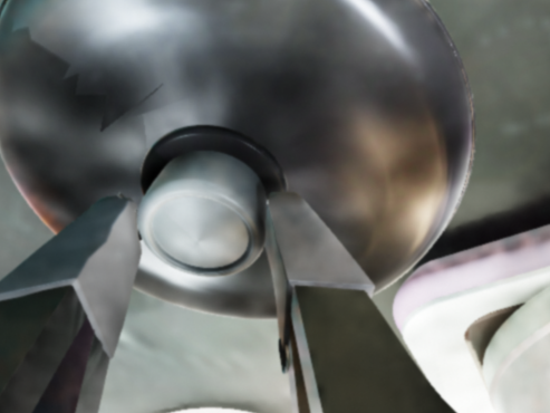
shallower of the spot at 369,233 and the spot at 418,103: The spot at 418,103.
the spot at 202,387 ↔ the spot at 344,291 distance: 23 centimeters.
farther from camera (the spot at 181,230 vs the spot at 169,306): The spot at 169,306.
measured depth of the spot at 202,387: 27 centimeters.
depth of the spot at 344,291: 7 centimeters.
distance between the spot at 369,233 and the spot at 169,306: 13 centimeters.
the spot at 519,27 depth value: 13 centimeters.
